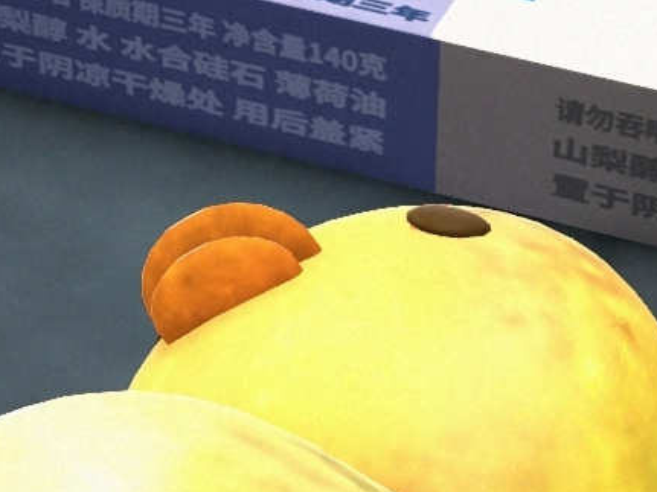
What's the depth to the spot at (427, 133) in inches? Round it.
27 inches

Say whether the spot at (554, 265) sits closer to the lens than the spot at (124, 373) does.
yes

Camera distance of the spot at (133, 194) in inches? Round it.
27 inches

The spot at (227, 72) vs the spot at (622, 404), which is nearer the lens?
the spot at (622, 404)

Estimate the camera's range to the spot at (301, 294). I need it in inches. Round it.
21 inches

